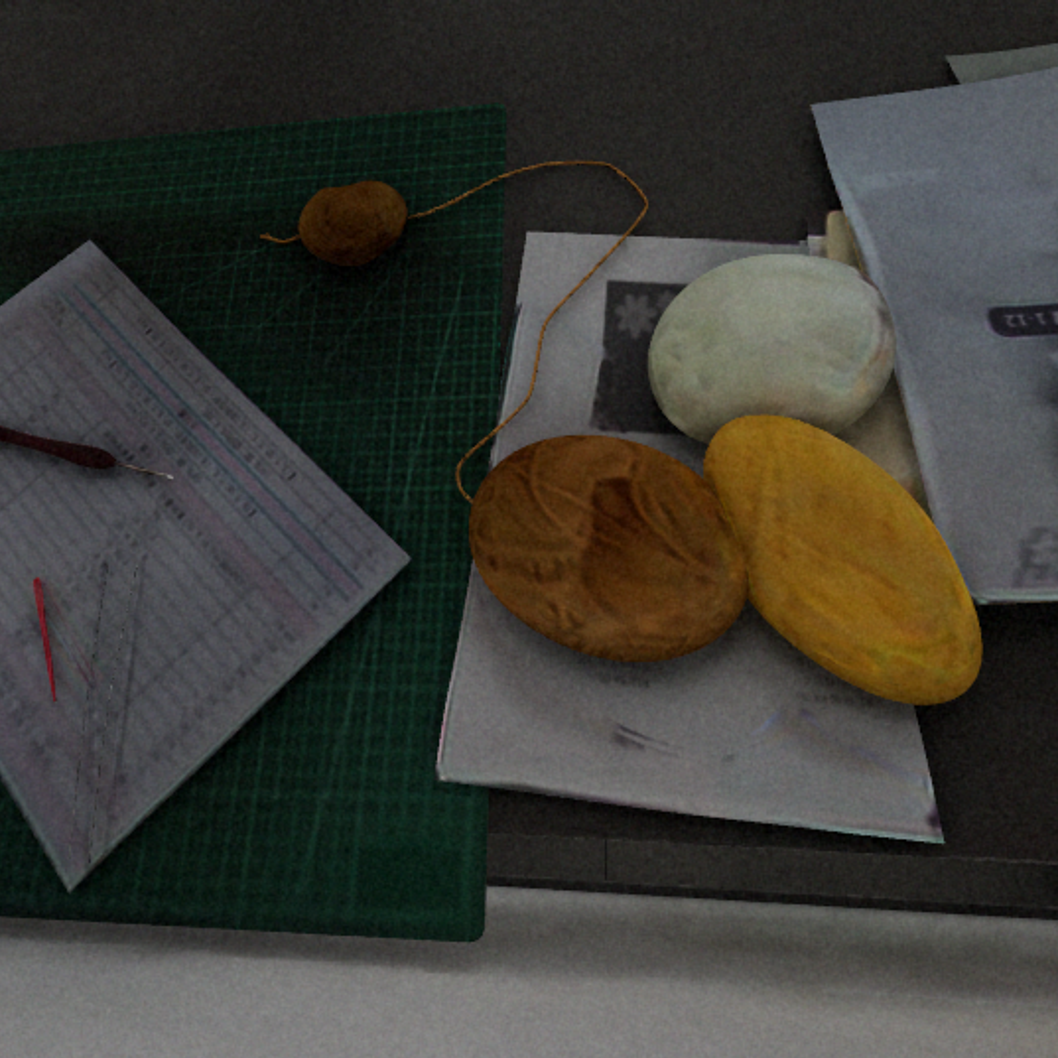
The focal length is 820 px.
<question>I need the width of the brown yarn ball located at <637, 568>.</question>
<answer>11.1 centimetres.</answer>
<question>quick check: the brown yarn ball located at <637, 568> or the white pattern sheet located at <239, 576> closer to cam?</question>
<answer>The brown yarn ball.</answer>
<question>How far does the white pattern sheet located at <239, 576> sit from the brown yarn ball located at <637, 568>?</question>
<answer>19.5 centimetres.</answer>
